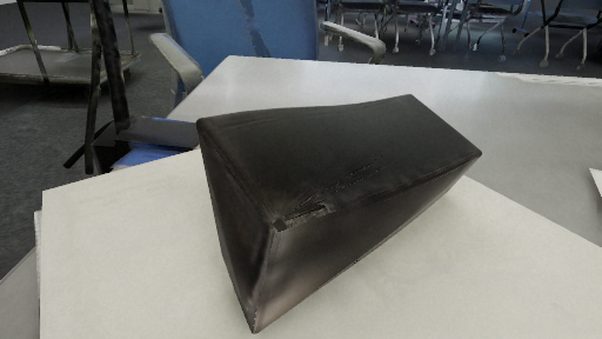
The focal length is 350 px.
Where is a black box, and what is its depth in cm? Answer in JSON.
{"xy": [288, 181], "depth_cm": 10.4}
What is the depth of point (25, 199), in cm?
133.7
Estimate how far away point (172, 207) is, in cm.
16.7
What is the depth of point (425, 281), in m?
0.137
